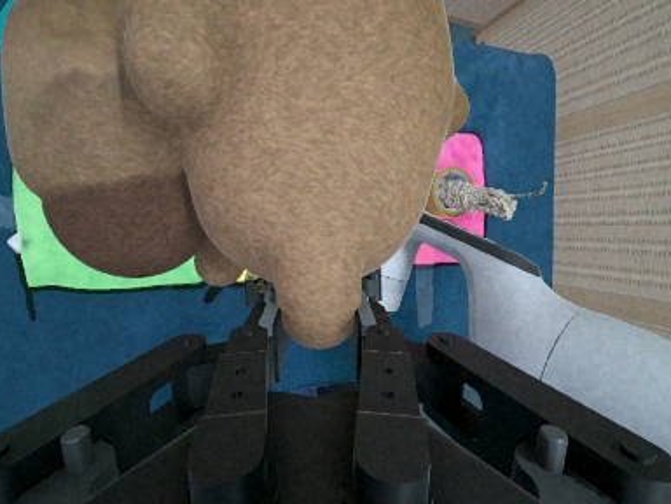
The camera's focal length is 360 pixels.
the rope @ (488, 200) camera depth: 67.6 centimetres
lens-to-spot at (633, 147) distance: 114.2 centimetres
distance from the spot at (633, 147) to the rope @ (488, 200): 81.2 centimetres
camera range to the spot at (456, 340): 11.0 centimetres
camera range to the spot at (107, 424): 7.9 centimetres
excess range of the spot at (621, 18) relative to the spot at (72, 289): 55.7 centimetres
distance from camera to the spot at (507, 212): 66.7 centimetres
